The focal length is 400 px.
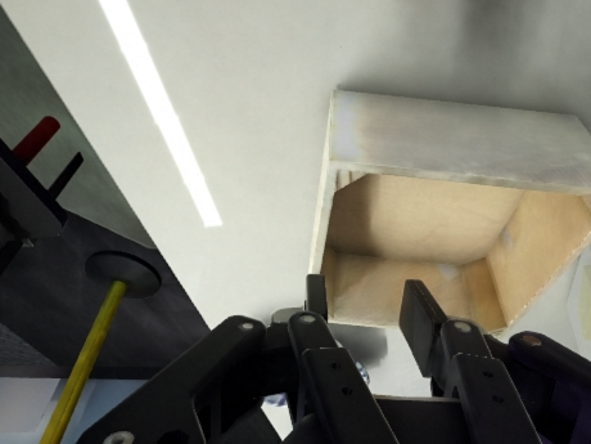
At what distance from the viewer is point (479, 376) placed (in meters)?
0.093

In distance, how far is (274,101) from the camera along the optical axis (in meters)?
0.223

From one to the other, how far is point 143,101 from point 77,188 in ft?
4.750

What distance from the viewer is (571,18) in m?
0.181

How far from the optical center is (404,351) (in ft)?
1.362

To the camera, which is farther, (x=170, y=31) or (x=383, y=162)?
(x=170, y=31)

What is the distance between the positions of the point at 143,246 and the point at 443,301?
1606 mm

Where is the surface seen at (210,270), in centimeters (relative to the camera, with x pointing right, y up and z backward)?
(-7.2, -4.1, -34.0)

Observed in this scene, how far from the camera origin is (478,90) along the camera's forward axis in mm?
209

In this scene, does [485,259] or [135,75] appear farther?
[485,259]

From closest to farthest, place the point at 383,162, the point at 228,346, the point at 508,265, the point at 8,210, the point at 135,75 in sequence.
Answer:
1. the point at 228,346
2. the point at 383,162
3. the point at 135,75
4. the point at 508,265
5. the point at 8,210

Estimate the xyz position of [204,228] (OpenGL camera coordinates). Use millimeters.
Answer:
(-68, -5, -302)

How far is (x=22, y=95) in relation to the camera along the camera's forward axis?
1.230 metres

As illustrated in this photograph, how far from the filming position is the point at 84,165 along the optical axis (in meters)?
1.406

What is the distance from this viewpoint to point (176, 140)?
0.811 feet

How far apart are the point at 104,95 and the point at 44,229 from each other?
0.314 m

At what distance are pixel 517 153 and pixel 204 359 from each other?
164 mm
